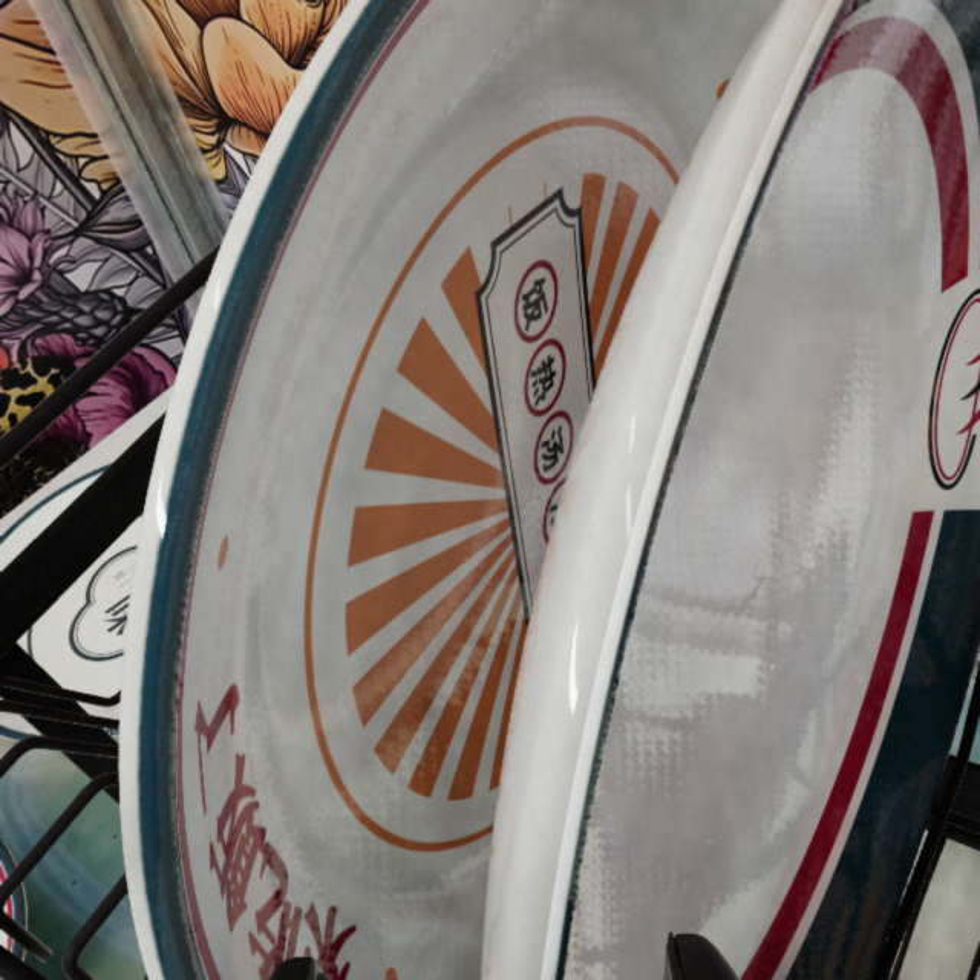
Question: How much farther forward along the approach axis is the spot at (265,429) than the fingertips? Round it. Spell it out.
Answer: Five centimetres.

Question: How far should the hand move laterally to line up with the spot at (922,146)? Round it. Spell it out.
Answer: Seven centimetres to the right.

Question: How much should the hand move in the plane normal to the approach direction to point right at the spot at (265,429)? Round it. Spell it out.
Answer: Two centimetres to the left, then three centimetres up.

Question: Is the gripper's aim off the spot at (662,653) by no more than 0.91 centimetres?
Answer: No.

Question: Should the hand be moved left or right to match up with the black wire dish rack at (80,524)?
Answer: Left.

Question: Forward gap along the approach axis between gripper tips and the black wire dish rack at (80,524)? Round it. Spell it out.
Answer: Nineteen centimetres.

